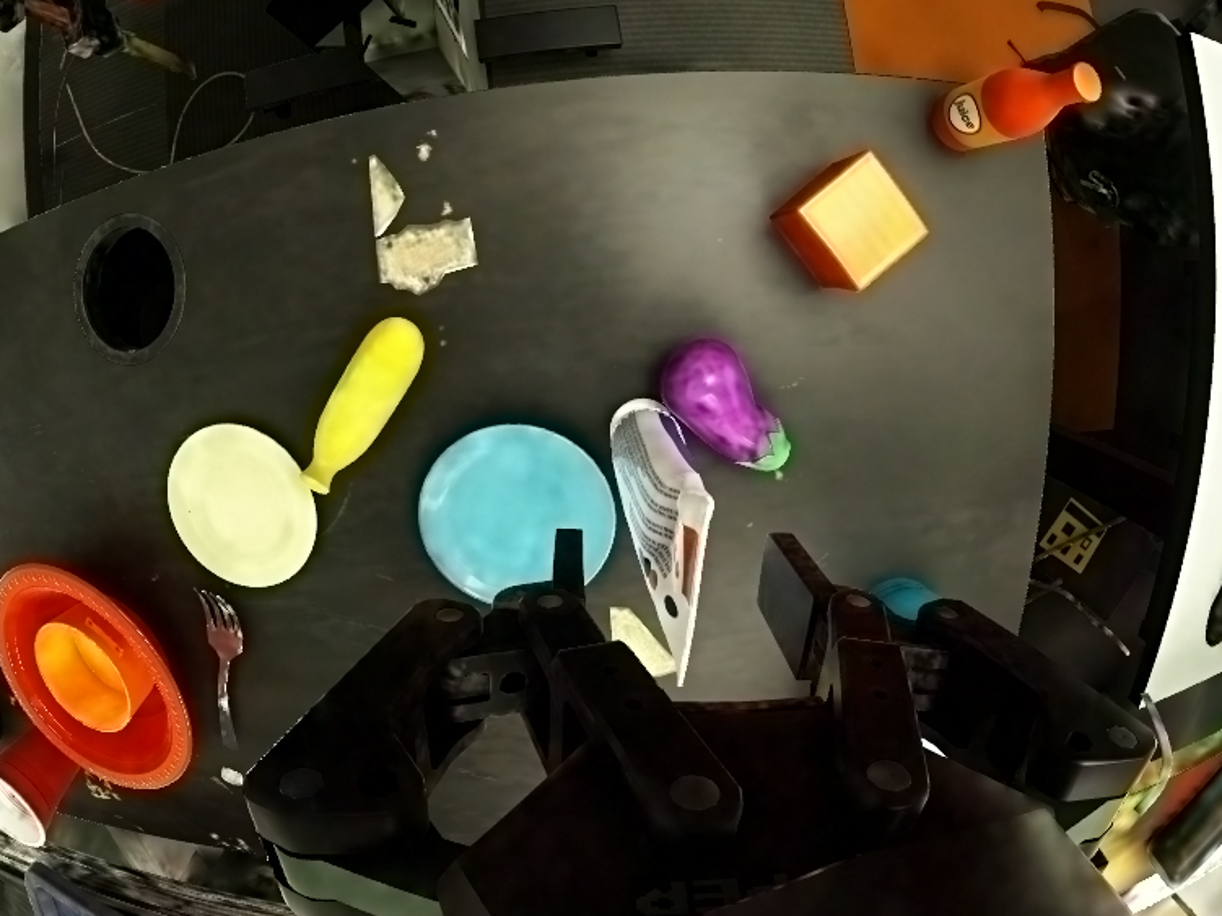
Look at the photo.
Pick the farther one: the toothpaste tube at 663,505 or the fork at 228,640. the fork
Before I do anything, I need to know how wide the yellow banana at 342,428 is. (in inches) around 1.2 inches
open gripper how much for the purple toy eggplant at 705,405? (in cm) around 3.2 centimeters
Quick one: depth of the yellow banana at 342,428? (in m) around 0.298 meters
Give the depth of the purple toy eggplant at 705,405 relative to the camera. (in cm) around 28.4 centimeters
